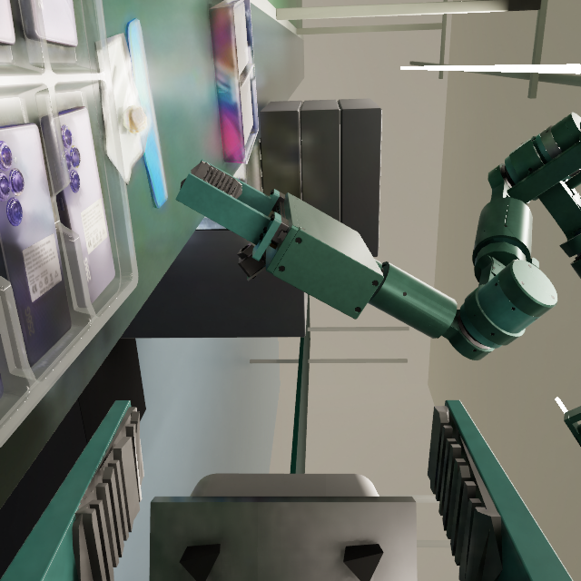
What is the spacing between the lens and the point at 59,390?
0.480 meters

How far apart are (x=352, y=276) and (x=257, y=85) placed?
5.416 feet

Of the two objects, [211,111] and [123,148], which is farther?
[211,111]

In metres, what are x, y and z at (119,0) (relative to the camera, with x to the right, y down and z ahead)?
(-0.187, -0.317, 0.633)

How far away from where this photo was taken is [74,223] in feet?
1.592

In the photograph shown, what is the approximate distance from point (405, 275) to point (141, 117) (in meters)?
0.327

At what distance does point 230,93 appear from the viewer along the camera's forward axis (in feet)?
3.954

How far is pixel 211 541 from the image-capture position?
0.192 ft

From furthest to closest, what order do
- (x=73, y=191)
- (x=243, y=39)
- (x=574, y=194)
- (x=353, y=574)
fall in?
(x=243, y=39), (x=574, y=194), (x=73, y=191), (x=353, y=574)

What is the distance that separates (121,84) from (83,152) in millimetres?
159

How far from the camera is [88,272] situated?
20.16 inches

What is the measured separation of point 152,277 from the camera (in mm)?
741

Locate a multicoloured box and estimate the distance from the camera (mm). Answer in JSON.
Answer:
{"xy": [231, 81], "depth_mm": 1193}

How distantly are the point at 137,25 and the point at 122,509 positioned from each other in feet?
2.197

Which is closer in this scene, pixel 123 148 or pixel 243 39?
pixel 123 148

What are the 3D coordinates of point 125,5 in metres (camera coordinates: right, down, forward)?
(-0.186, -0.321, 0.653)

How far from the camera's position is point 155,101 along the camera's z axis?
76.6 centimetres

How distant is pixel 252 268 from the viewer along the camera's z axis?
0.531 meters
